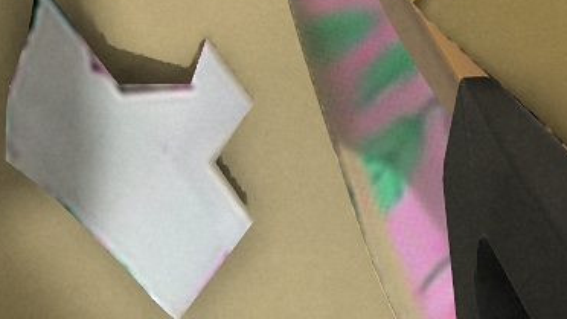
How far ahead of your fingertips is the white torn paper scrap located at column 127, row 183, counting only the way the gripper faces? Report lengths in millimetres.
81

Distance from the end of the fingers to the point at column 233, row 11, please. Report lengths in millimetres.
139

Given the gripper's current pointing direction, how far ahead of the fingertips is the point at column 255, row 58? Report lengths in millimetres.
106

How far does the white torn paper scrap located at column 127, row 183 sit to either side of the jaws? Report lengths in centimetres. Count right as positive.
-1.6

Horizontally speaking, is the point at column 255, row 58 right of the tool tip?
yes

